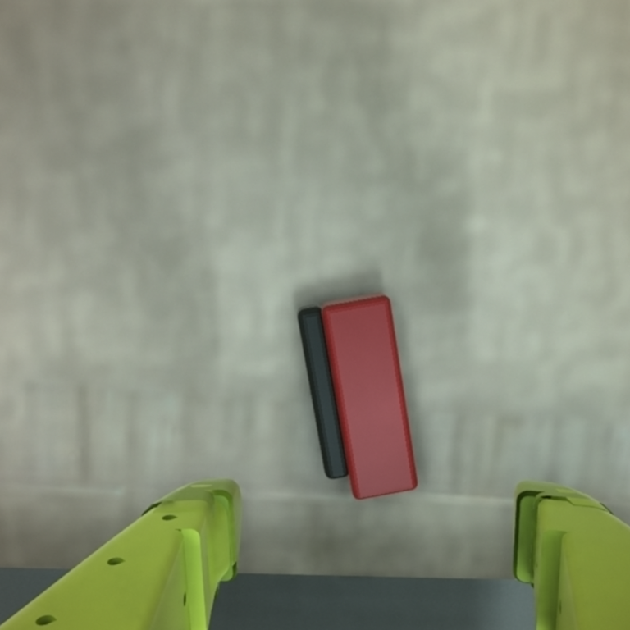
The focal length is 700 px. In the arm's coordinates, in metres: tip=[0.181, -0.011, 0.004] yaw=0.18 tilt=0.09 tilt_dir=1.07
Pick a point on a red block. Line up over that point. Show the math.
Red block: pixel (342, 337)
Spot straight below the gripper: (324, 442)
Offset right in the picture ~ 0.002 m
Offset up in the picture ~ 0.018 m
Picture right, in the arm's axes = (cos(yaw), sin(yaw)) = (cos(0.18), sin(0.18)) = (0.984, 0.179)
Picture up, in the arm's axes = (-sin(yaw), cos(yaw)) = (-0.179, 0.984)
Move = offset right * picture right + offset up * picture up = 0.002 * (0.984, 0.179) + 0.018 * (-0.179, 0.984) = (-0.001, 0.018) m
New position = tip + move = (0.181, -0.011) + (-0.001, 0.018) = (0.180, 0.007) m
Distance to move = sqrt((-0.001)**2 + 0.018**2) = 0.018 m
Lined up before the move (within 0.02 m)? 0.018 < 0.02, so yes
